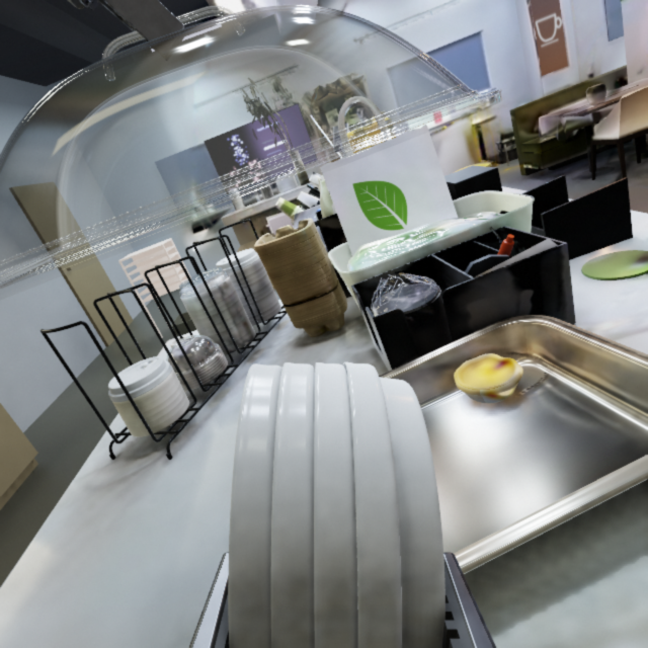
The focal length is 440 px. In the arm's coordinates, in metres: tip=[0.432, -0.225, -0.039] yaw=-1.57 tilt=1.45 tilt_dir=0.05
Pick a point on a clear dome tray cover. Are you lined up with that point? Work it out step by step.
Clear dome tray cover: pixel (359, 84)
Where the gripper would land, going straight down: (352, 620)
Offset right in the image ≈ 0.061 m
Offset up in the image ≈ 0.209 m
Image right, in the arm's axes = (cos(yaw), sin(yaw)) = (cos(-1.57), sin(-1.57)) = (0.001, -1.000)
Image up, in the arm's axes = (-sin(yaw), cos(yaw)) = (1.000, 0.001)
Move = offset right × image right + offset up × image up = 0.061 × (0.001, -1.000) + 0.209 × (1.000, 0.001) = (0.209, -0.061) m
New position = tip + move = (0.432, -0.225) + (0.209, -0.061) = (0.641, -0.286) m
Length of the move = √(0.209² + (-0.061)²) = 0.218 m
Lined up (within 0.02 m)? 0.218 ≥ 0.02, so no
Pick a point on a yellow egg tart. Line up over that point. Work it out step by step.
Yellow egg tart: pixel (493, 384)
Where the gripper would land, going straight down: (352, 620)
Offset right in the image ≈ 0.116 m
Offset up in the image ≈ 0.318 m
Image right, in the arm's axes = (cos(yaw), sin(yaw)) = (cos(-1.57), sin(-1.57)) = (0.001, -1.000)
Image up, in the arm's axes = (-sin(yaw), cos(yaw)) = (1.000, 0.001)
Move = offset right × image right + offset up × image up = 0.116 × (0.001, -1.000) + 0.318 × (1.000, 0.001) = (0.318, -0.116) m
New position = tip + move = (0.432, -0.225) + (0.318, -0.116) = (0.750, -0.341) m
Length of the move = √(0.318² + (-0.116)²) = 0.338 m
Lined up to begin with (within 0.02 m)? 0.338 ≥ 0.02, so no
